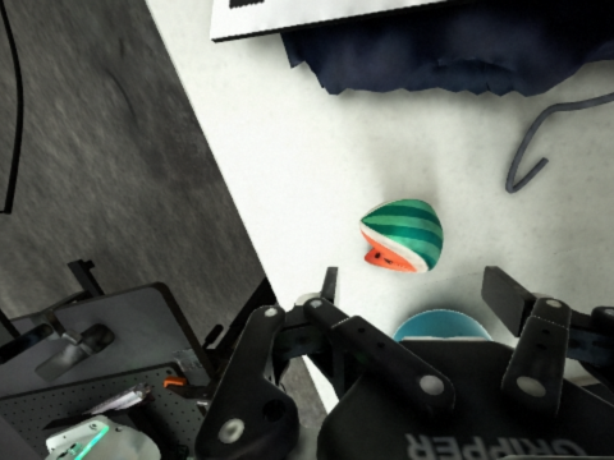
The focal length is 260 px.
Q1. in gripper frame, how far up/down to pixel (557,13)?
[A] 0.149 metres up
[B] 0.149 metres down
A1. A

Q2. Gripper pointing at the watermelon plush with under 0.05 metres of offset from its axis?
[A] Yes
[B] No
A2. A

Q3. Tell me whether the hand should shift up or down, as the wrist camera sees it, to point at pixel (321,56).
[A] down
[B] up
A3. B

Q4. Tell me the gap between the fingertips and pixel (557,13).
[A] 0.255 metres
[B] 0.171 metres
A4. B

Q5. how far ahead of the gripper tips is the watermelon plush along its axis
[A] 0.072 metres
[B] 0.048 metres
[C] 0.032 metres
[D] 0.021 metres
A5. D

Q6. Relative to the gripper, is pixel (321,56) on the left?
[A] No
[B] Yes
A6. B

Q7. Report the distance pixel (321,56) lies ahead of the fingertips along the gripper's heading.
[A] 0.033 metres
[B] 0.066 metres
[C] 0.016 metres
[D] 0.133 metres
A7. B

